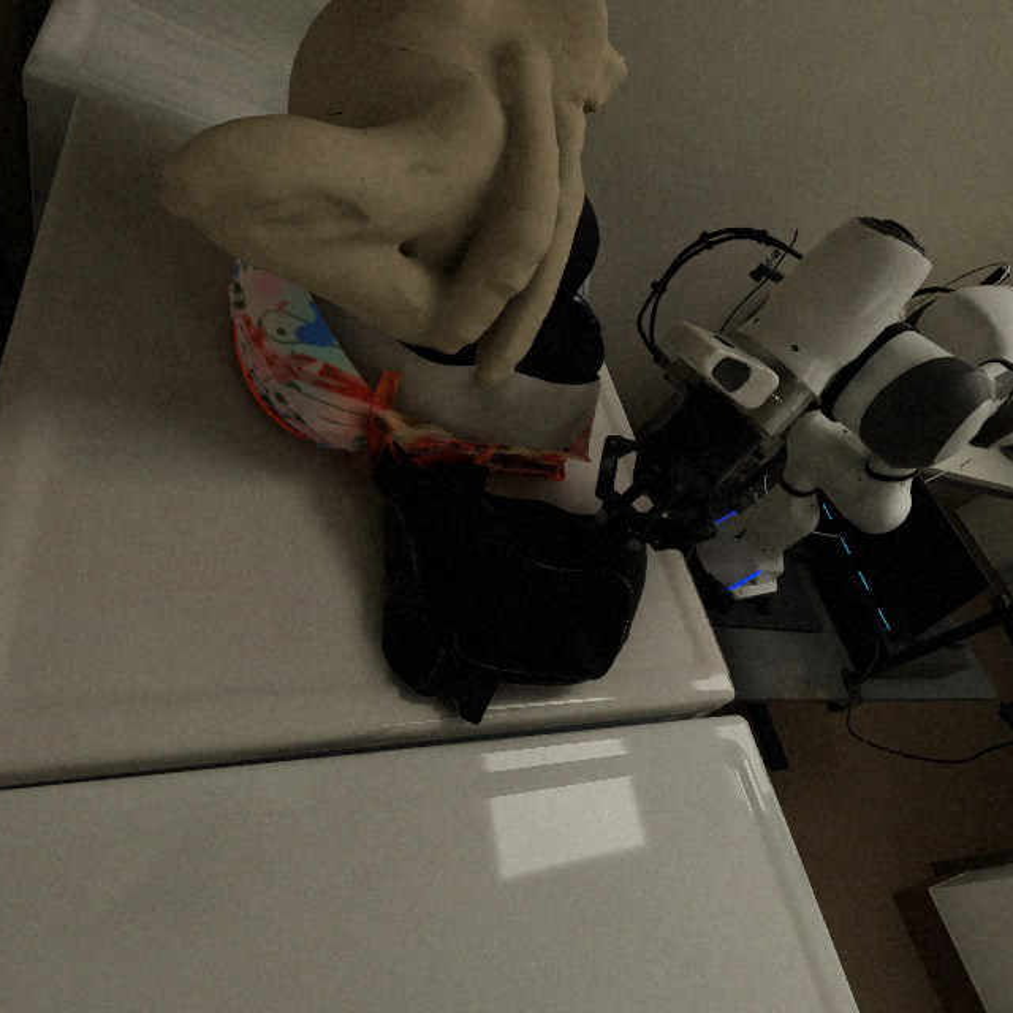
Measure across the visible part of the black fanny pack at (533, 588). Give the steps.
Real size ≈ 18.9 cm
Edges: (413, 567), (637, 606)
Apparent size = √((637 − 413)² + (606 − 567)²) = 227 px
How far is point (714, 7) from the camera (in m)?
1.49
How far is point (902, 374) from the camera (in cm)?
50.5
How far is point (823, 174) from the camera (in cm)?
195.3
